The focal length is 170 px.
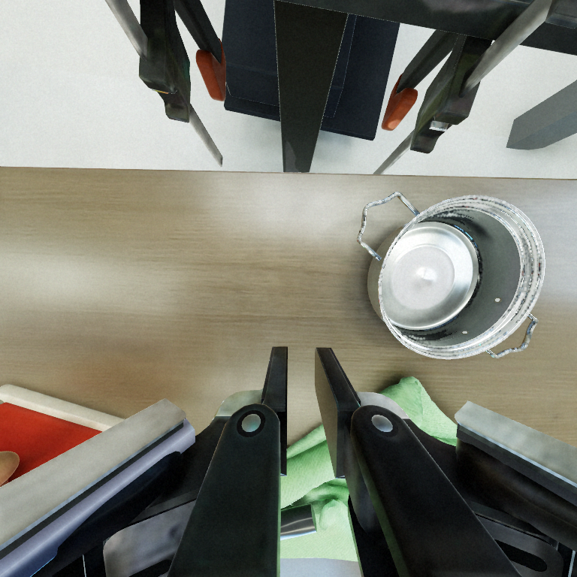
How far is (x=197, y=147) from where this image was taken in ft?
2.46

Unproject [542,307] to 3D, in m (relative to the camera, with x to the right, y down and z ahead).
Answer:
(0.206, 0.016, 0.137)

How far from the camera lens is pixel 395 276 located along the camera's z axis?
0.429 feet

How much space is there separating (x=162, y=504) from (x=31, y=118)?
150.7cm

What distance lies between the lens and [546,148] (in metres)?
0.76

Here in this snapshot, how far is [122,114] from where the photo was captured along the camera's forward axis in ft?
2.40

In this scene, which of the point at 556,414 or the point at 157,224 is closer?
the point at 157,224

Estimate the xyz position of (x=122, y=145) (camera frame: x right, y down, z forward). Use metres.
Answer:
(-0.732, -0.632, 0.748)

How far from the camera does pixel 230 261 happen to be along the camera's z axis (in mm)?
130

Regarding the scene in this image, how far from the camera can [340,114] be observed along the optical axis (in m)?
0.59

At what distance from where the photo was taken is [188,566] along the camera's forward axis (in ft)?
0.06

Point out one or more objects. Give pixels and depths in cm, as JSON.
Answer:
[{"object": "silver pot", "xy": [448, 258], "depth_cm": 12.9}]

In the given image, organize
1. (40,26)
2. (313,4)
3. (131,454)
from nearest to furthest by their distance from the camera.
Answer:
1. (131,454)
2. (313,4)
3. (40,26)

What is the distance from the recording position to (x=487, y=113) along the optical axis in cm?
73.7

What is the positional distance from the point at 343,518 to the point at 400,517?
0.22 meters

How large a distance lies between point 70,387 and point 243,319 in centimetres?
16.5

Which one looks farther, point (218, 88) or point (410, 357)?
point (218, 88)

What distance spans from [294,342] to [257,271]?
6.6 cm
